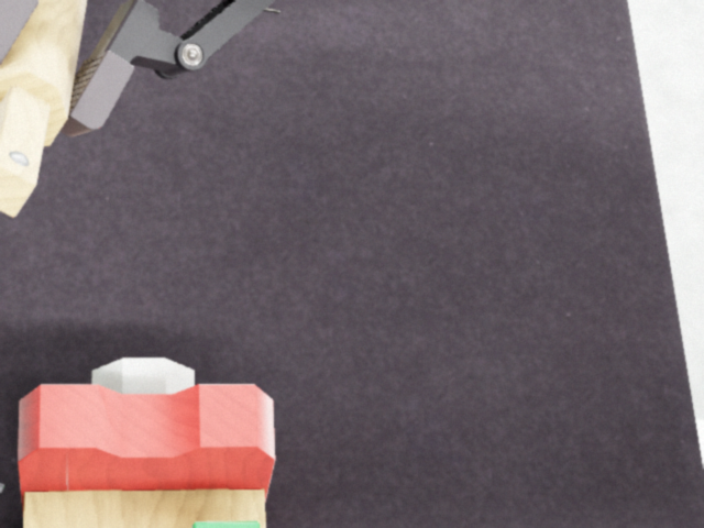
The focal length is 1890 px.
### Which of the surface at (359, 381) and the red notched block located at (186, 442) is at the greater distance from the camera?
The surface at (359, 381)

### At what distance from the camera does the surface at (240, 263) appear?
22 in

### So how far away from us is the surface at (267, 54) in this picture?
23 in

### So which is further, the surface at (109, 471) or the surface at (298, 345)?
The surface at (298, 345)

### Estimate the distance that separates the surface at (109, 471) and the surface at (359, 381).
4 in

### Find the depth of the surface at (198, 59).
17 in

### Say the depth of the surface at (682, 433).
22 in

